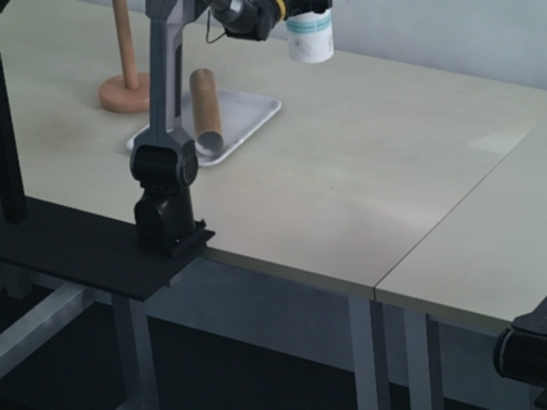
distance camera the empty brown cardboard tube seen at <199, 80>
=> 3.97 m
Say the depth of the paper towel holder seen at <122, 91>.
=> 4.05 m
Is pixel <339, 297> less than 6 m away from where the picture was taken? (Y/N)
=> Y
What distance is there between the paper towel holder seen at <122, 91> and the empty brown cardboard tube seen at <199, 80>?
=> 0.16 m
